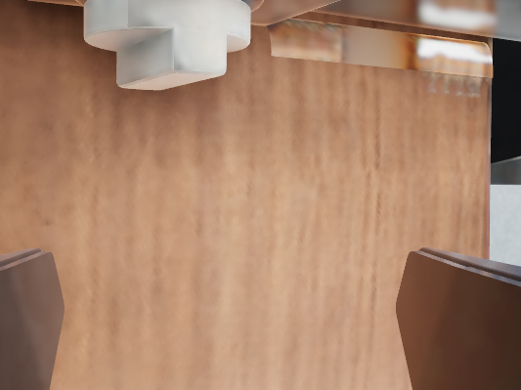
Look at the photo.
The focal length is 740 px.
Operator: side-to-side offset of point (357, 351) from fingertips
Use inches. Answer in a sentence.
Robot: Centering the tool tip on point (357, 351) calls for a sideways translation of 1.2 in to the right.
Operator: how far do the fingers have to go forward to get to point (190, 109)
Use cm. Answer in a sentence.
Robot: The approach depth from the fingertips to point (190, 109) is about 5.7 cm.
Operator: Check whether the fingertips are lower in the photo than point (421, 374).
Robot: No.
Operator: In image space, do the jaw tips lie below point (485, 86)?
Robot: Yes.
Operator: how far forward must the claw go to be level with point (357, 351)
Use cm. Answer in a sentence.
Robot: The approach-axis offset between the TCP and point (357, 351) is 3.6 cm.
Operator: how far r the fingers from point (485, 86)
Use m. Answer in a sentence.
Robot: The separation between the fingertips and point (485, 86) measures 0.113 m.
